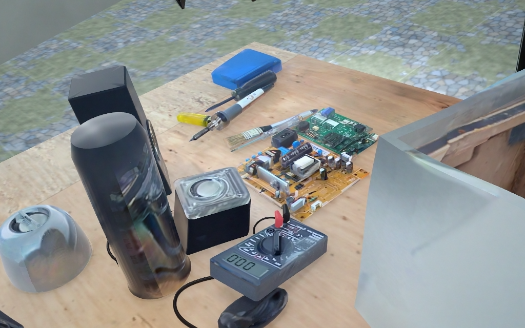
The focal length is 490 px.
direct distance the multimeter near (242, 262)–the round speaker near (42, 238) (centimeters) = 22.9
the multimeter near (242, 262) depth from viewpoint (centimeters) = 49.7
depth at the round speaker near (42, 238) (centimeters) = 54.4
